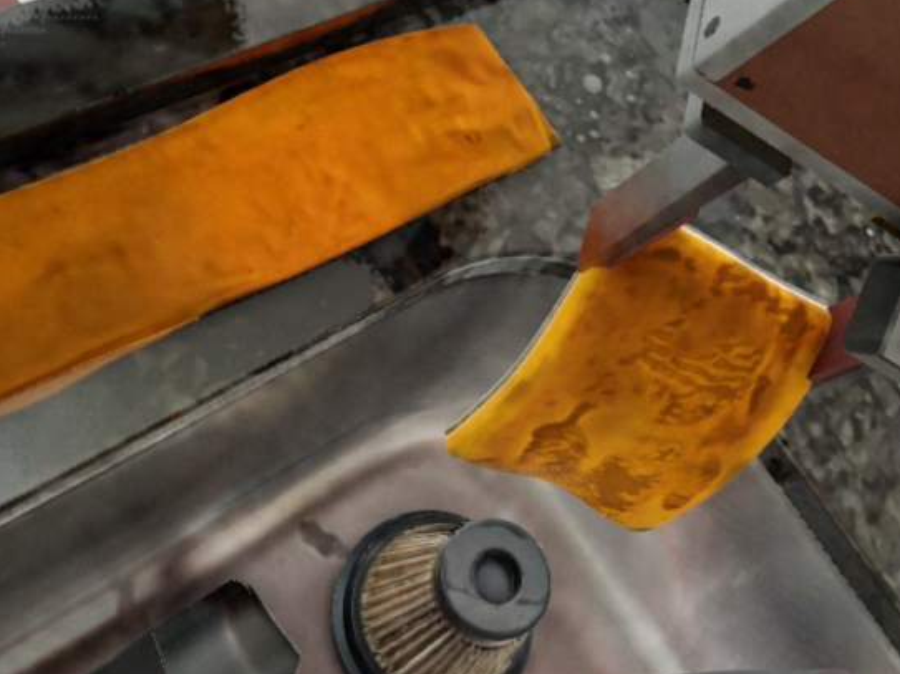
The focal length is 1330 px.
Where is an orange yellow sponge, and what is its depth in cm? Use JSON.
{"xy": [597, 408], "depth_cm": 36.0}
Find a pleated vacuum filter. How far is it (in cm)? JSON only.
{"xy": [445, 577], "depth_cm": 53.7}
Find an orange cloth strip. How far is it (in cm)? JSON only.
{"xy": [150, 231], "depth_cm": 46.2}
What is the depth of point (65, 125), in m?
0.458
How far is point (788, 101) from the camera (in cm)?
26.8
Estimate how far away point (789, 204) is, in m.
0.597
